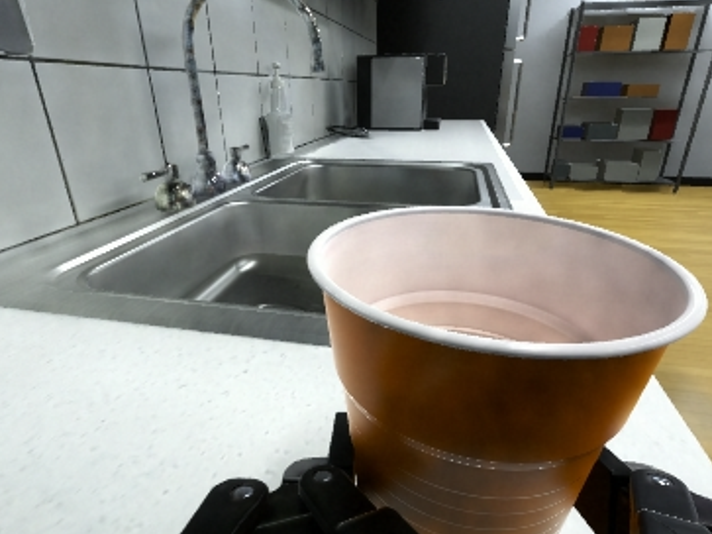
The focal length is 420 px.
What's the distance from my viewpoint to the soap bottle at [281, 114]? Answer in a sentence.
It's about 104.6 centimeters away.

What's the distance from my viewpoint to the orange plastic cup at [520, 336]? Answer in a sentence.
It's about 14.9 centimeters away.

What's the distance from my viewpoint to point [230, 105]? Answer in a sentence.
It's about 92.1 centimeters away.

